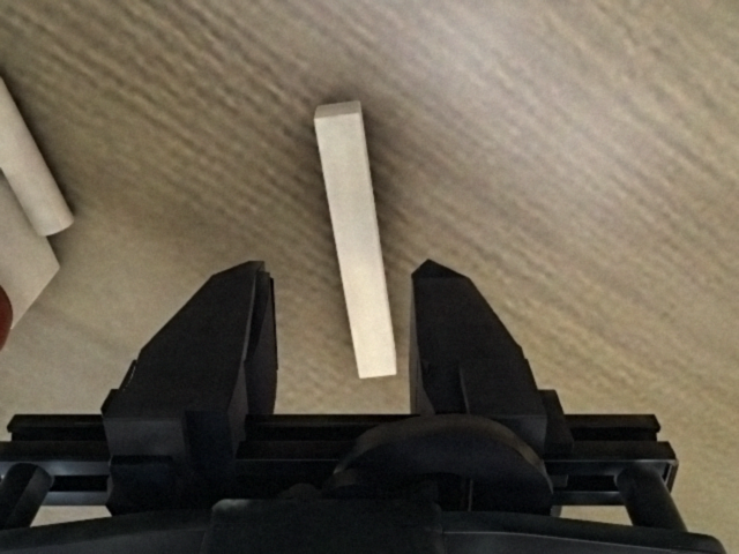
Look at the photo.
1. Need to know the nearer one: the small wooden rod at [21, 173] or the point at [102, 308].
(A) the small wooden rod at [21, 173]
(B) the point at [102, 308]
(A)
2. What is the distance between the camera and the point at [515, 208]?
(A) 0.29 m
(B) 0.49 m
(C) 0.17 m
(C)
3. Find the depth of the point at [98, 423].
(A) 0.17 m
(B) 0.11 m
(B)
4. The point at [646, 106] is how far from the camera?
(A) 0.16 m
(B) 0.10 m
(C) 0.25 m
(A)
5. Tell me the distance from the viewpoint to the point at [671, 223].
(A) 0.17 m
(B) 0.32 m
(C) 0.60 m
(A)
6. Distance of the point at [427, 289] from camera < 0.3 m?
(A) Yes
(B) No
(A)
7. How far does the point at [715, 127] lie from the point of view of this shot?
(A) 0.16 m
(B) 0.27 m
(C) 0.10 m
(A)
8. Estimate how far the point at [515, 208] lies from the small wooden rod at [21, 173] in the physical scene.
(A) 0.06 m
(B) 0.11 m
(C) 0.03 m
(B)
